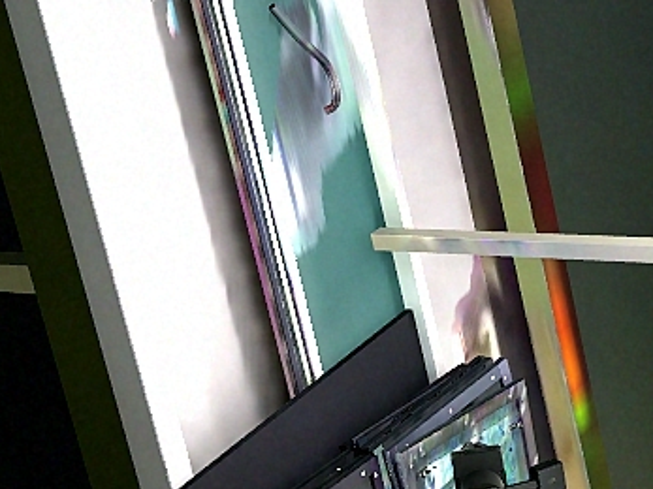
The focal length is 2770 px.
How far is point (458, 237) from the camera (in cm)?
370.6
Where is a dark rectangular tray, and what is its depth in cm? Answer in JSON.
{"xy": [469, 392], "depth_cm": 380.0}
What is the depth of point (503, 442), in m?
3.848
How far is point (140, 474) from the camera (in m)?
3.529
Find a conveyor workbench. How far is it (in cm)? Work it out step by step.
Location: (113, 277)
Endpoints: (118, 413), (171, 398)
Size in the image = √((171 - 118)² + (413 - 398)²) = 55 px
Physical size ≈ 7.0 cm
Distance = focal length × physical size / size in the image = 2770 × 7.0 / 55 = 352.5 cm
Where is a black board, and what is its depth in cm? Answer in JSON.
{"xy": [332, 403], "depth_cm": 373.1}
